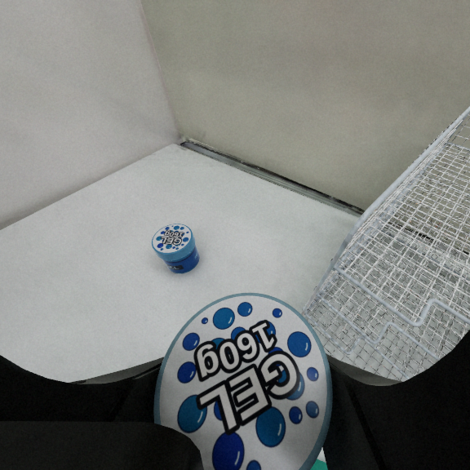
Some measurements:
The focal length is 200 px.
The lateral shift required before the jaws line up with the white wire desk organizer @ (366, 231) is 4.0 inches to the right.
In image space, the end effector points at the white wire desk organizer @ (366, 231) after moving up.
Along the tool axis, the white wire desk organizer @ (366, 231) sits beyond the tool tip by 3.3 inches.
